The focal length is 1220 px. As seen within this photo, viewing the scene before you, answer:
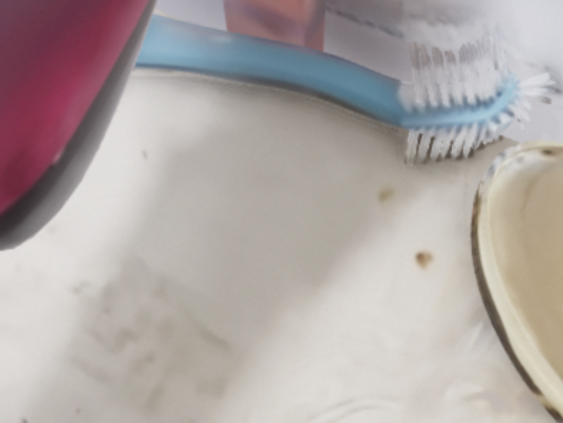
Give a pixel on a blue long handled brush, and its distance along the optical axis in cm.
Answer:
(367, 96), 55.9 cm

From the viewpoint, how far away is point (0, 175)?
0.278 meters

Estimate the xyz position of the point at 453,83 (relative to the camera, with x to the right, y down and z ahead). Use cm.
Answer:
(7.8, -5.8, 54.6)

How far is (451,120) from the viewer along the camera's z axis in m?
0.554

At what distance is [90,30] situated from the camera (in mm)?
285

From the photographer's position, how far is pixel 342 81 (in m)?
0.563

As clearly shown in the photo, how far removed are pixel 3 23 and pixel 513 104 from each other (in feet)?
1.120

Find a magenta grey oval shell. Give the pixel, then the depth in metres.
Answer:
[96,2], 0.283 metres

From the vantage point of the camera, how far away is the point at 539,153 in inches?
20.15

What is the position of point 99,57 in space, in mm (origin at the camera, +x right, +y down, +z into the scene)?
(-44, -37, 296)

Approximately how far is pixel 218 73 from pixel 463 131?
11.8 centimetres

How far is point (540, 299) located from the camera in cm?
48.6

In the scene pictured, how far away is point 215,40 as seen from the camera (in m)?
0.576

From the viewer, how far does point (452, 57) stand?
54.4 centimetres
